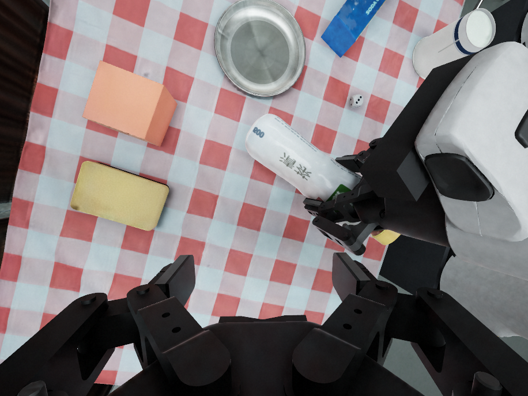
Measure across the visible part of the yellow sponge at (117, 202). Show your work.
Physical span ~ 7.3 cm
Edge pixels: (112, 220), (127, 171)
Span in the image = sqrt((127 - 112)**2 + (220 - 171)**2) = 51 px
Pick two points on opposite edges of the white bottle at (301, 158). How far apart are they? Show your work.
Physical span ~ 5.4 cm
Edge pixels: (286, 180), (312, 144)
Span in the image = sqrt((312 - 286)**2 + (180 - 144)**2) = 44 px
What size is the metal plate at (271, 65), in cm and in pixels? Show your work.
Physical span ~ 13.8 cm
Edge pixels: (220, 66), (300, 26)
Span in the image = sqrt((300 - 220)**2 + (66 - 26)**2) = 89 px
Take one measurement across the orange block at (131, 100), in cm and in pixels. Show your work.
Physical span ~ 7.1 cm
Edge pixels: (119, 131), (141, 76)
Span in the image = sqrt((141 - 119)**2 + (131 - 76)**2) = 59 px
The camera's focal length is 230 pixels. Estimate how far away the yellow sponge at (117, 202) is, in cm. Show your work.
Depth = focal length * physical span / span in the image = 230 * 7.3 / 51 = 32.9 cm
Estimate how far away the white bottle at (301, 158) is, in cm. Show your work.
Depth = focal length * physical span / span in the image = 230 * 5.4 / 44 = 28.2 cm
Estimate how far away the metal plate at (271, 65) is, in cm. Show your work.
Depth = focal length * physical span / span in the image = 230 * 13.8 / 89 = 35.7 cm
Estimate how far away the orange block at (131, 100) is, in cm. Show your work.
Depth = focal length * physical span / span in the image = 230 * 7.1 / 59 = 27.7 cm
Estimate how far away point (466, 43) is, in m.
0.336
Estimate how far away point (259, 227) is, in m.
0.393
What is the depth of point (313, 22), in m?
0.372
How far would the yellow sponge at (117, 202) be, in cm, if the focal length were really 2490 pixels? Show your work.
Depth = focal length * physical span / span in the image = 2490 * 7.3 / 51 = 356.4 cm
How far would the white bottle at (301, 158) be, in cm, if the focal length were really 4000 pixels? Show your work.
Depth = focal length * physical span / span in the image = 4000 * 5.4 / 44 = 490.9 cm
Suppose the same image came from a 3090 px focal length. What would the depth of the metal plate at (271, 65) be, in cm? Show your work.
Depth = focal length * physical span / span in the image = 3090 * 13.8 / 89 = 479.1 cm
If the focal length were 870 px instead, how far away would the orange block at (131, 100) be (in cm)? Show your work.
Depth = focal length * physical span / span in the image = 870 * 7.1 / 59 = 104.7 cm
